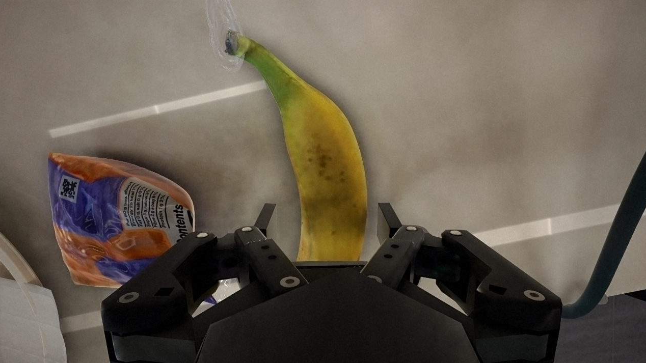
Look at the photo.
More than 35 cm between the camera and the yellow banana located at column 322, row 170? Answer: no
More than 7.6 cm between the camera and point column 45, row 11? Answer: yes
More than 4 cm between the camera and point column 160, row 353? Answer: yes
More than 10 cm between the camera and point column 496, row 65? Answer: yes
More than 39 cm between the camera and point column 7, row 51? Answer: no
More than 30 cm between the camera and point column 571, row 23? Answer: no
